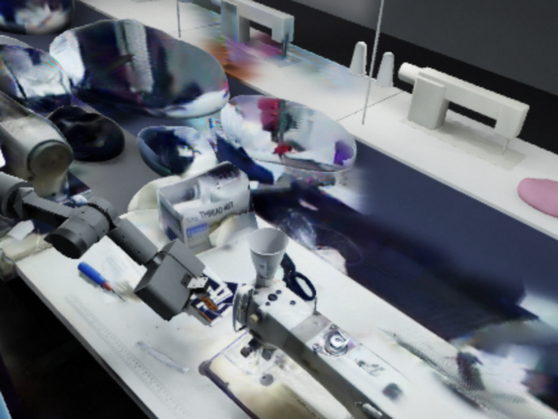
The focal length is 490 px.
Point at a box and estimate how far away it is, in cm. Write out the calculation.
Position in the image: (198, 208)
Edge pixels: (161, 228), (250, 193)
Span in pixels = √((250 - 161)² + (228 - 193)²) = 96 px
Physical span ≈ 24.4 cm
Depth = focal length × physical span / span in pixels = 490 × 24.4 / 96 = 124.5 cm
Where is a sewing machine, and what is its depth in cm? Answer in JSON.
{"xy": [302, 409], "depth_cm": 92.9}
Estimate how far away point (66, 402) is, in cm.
163.8
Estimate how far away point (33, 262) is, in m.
1.14
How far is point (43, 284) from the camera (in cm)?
109.3
